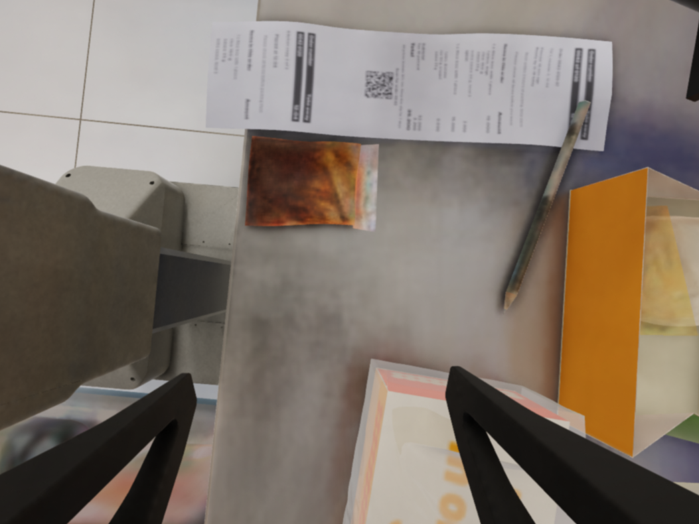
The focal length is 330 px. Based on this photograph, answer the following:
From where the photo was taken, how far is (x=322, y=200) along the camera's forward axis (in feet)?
0.797

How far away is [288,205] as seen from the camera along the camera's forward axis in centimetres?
24.1

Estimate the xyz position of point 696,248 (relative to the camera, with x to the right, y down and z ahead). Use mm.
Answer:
(207, -8, 212)

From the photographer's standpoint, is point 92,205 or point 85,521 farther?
point 85,521

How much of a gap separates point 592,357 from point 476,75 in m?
0.215

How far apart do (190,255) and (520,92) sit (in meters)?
0.503

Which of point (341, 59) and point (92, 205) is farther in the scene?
point (92, 205)

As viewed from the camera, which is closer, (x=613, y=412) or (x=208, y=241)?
(x=613, y=412)

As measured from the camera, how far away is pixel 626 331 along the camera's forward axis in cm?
20.9

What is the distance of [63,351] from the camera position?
0.262m

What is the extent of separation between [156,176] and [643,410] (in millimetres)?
845

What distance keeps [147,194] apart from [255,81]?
56.3 centimetres

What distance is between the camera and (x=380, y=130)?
0.254m

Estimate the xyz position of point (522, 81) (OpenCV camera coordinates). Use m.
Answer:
(0.127, -0.134, 0.261)

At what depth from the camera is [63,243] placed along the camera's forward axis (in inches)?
10.10

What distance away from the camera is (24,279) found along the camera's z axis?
224 mm

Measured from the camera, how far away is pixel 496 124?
0.848 feet
